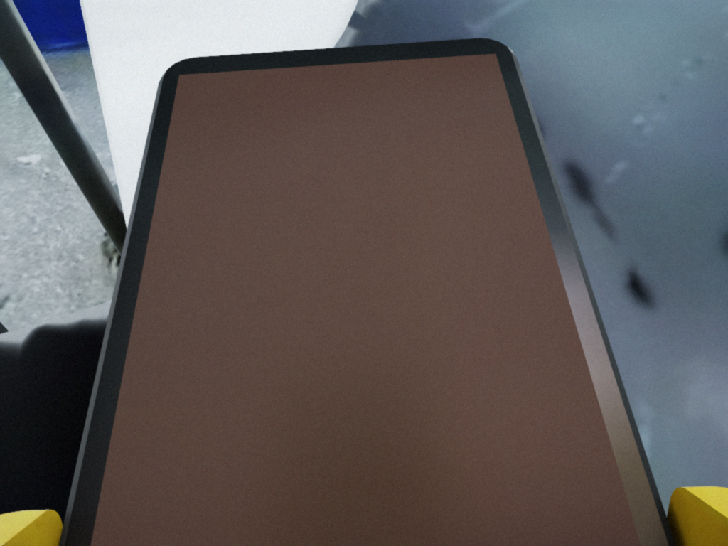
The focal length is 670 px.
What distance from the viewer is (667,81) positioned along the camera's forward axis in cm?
27.7

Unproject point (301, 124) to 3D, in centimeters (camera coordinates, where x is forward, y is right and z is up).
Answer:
(13.9, -1.3, 3.1)

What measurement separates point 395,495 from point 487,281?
3.9 cm

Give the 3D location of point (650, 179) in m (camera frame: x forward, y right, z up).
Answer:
(0.247, 0.105, 0.034)

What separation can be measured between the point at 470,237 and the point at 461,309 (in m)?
0.016

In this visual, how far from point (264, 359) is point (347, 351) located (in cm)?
1.3

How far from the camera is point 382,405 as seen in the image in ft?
0.325

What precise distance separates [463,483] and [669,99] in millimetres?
232

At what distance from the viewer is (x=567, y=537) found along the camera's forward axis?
0.086m

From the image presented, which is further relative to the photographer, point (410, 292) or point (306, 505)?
point (410, 292)

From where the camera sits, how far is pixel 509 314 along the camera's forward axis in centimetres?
10.8

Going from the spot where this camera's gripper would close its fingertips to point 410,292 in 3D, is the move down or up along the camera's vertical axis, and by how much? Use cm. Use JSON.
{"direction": "up", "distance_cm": 3.2}

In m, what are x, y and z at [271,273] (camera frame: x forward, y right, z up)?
(0.115, -0.016, 0.000)

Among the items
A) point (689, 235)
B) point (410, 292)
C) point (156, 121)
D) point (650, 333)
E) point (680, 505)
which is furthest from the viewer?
point (689, 235)

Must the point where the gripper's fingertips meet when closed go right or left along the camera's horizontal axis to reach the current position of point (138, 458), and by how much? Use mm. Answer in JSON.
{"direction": "left", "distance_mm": 32}

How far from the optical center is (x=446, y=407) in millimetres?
98

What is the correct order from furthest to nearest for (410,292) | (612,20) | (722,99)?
(612,20) > (722,99) > (410,292)

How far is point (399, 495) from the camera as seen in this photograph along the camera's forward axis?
91mm

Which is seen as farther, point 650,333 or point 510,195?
point 650,333

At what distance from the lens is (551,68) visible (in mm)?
283

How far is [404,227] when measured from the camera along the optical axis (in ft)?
0.394

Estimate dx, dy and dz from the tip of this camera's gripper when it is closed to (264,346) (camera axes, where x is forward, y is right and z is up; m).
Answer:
(0.014, -0.016, 0.023)

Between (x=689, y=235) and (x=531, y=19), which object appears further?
(x=531, y=19)

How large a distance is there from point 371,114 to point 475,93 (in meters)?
0.023

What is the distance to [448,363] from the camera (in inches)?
4.05

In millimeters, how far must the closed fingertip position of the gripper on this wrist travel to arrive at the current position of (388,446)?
11

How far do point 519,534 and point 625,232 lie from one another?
0.173 m
